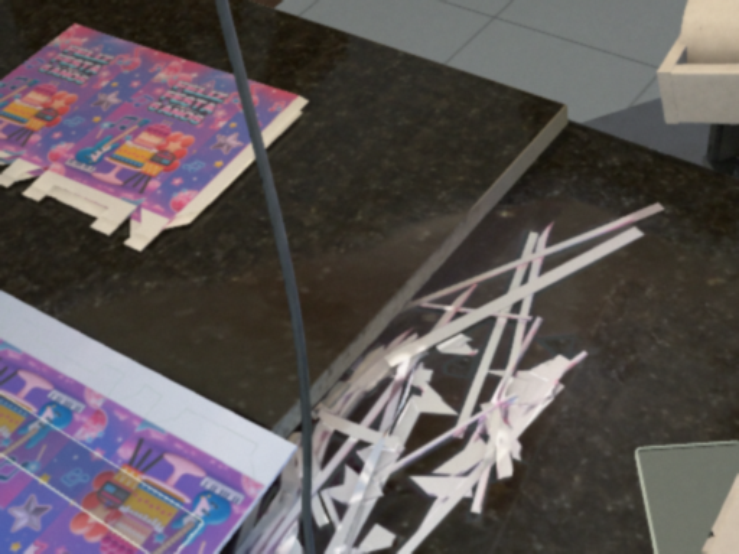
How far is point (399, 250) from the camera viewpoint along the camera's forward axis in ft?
2.65

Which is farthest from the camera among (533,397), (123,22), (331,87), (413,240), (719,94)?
(123,22)

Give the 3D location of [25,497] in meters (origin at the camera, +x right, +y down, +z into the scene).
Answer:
(-0.221, 0.141, 0.688)

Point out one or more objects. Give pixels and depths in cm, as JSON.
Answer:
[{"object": "paper offcut strip", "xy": [256, 544], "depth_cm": 69.1}, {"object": "dark grey cord", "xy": [279, 235], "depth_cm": 35.3}, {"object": "printed sheet", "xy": [159, 144], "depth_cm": 91.7}]

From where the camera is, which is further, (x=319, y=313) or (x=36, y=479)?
(x=319, y=313)

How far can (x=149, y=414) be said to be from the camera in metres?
0.72

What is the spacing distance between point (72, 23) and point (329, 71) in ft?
0.96

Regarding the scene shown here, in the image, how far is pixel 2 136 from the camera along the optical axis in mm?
952

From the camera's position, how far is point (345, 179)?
0.87 m

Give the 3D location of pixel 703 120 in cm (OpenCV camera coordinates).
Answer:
(15.4, -7.2, 49.4)

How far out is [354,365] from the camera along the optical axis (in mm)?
789

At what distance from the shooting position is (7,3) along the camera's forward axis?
1123 mm

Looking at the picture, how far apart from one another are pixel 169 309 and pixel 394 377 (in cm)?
17.4

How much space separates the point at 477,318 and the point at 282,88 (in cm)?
30.4

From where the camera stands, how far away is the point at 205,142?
0.91 metres

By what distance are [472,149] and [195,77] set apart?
0.28m

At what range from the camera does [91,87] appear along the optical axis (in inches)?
38.88

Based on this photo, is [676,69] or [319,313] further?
[319,313]
